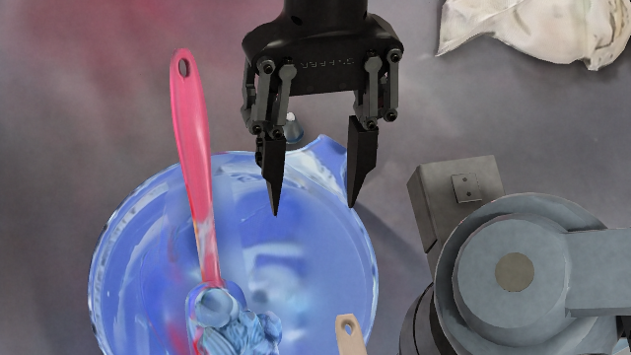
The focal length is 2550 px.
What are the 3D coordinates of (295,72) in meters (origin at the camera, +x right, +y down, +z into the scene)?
(-0.012, -0.061, 1.482)

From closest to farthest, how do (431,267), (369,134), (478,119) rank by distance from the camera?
(431,267) → (369,134) → (478,119)

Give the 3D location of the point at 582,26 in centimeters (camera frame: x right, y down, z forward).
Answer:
(19.6, -11.1, 187.3)

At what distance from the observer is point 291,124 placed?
1.843 metres

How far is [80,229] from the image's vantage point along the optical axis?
1.841 m

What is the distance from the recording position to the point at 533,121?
1.867 m

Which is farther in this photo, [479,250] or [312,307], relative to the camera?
[312,307]

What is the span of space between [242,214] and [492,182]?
0.518 m

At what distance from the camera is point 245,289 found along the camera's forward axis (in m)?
1.816

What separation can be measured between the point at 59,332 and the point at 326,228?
0.676ft

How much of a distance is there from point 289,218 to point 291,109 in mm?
107

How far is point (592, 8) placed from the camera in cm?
187.3

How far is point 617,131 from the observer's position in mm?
1863

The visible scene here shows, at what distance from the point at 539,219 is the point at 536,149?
663mm

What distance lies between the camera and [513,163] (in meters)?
1.855

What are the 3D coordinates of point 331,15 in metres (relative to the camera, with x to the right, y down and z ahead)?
(0.009, -0.093, 1.461)

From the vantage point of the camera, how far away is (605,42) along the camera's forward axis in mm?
1871

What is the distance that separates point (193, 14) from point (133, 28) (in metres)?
0.046

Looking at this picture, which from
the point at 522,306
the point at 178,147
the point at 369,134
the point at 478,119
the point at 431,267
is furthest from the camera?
the point at 478,119

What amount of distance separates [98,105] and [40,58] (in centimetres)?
5.8

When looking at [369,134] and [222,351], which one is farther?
[222,351]

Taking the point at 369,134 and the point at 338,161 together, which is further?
the point at 338,161

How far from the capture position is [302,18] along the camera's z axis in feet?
4.811
